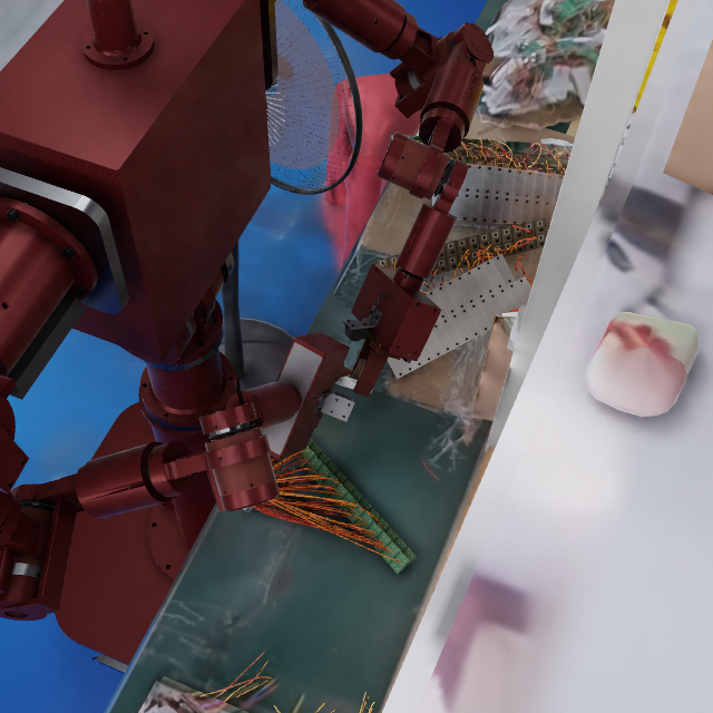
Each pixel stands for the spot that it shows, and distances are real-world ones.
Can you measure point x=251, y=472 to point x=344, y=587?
0.4 metres

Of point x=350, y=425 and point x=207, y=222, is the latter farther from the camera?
No

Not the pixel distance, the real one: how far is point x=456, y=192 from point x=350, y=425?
0.4 metres

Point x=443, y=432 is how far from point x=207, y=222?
0.5 metres

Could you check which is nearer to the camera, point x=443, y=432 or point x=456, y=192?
Point x=456, y=192

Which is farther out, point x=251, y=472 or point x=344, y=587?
Point x=344, y=587

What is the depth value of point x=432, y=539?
1.4 metres

